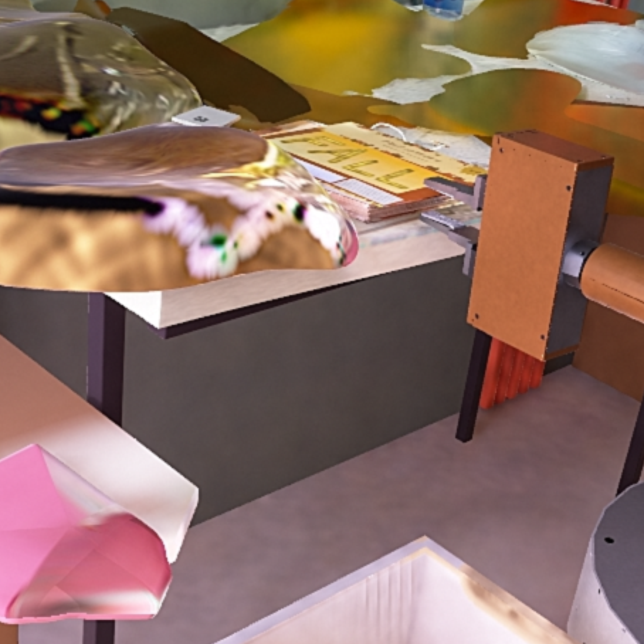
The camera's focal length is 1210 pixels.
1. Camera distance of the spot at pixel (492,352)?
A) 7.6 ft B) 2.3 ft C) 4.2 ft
A
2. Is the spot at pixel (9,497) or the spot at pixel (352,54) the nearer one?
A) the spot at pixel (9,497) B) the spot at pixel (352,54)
A
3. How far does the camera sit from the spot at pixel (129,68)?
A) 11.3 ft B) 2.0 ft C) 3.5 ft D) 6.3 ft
C
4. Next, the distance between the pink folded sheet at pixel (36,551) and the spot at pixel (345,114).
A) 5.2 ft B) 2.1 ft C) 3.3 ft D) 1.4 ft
B
